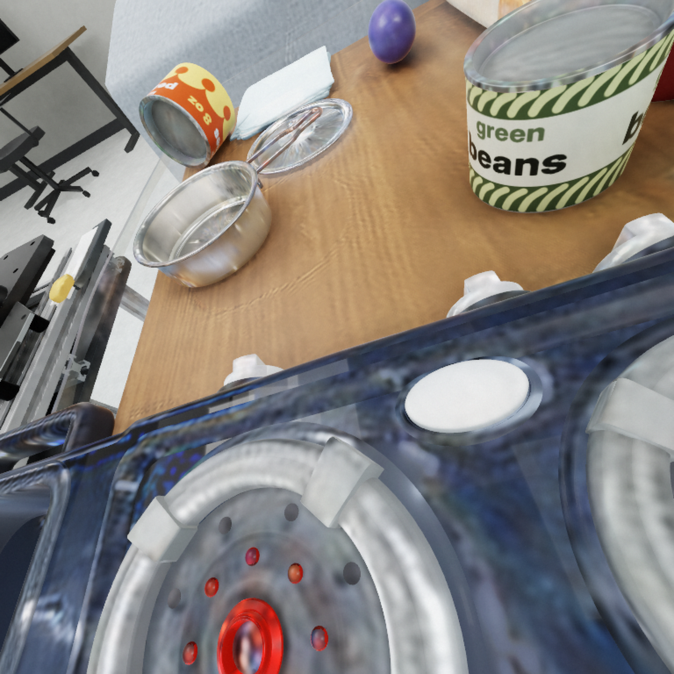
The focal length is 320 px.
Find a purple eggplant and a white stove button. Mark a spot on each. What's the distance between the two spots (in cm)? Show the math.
Purple eggplant: pixel (397, 14), depth ~ 24.7 cm
White stove button: pixel (448, 411), depth ~ 7.7 cm
Difference across the image ~ 26.5 cm
Depth difference = 24.7 - 7.7 = 17.0 cm
Total distance = sqrt(difference across the image**2 + depth difference**2) = sqrt(26.5**2 + 17.0**2) = 31.5 cm
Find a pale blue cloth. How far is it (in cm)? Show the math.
Pixel: (262, 111)
Edge pixels: (237, 118), (330, 69)
Apparent size = sqrt((330 - 237)**2 + (118 - 69)**2) = 105 px
Real size ~ 10.6 cm
Depth = focal length * real size / apparent size = 320 * 10.6 / 105 = 32.3 cm
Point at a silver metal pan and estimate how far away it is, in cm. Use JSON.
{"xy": [218, 218], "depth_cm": 25.7}
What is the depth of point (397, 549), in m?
0.064
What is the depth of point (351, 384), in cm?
9.3
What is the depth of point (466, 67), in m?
0.131
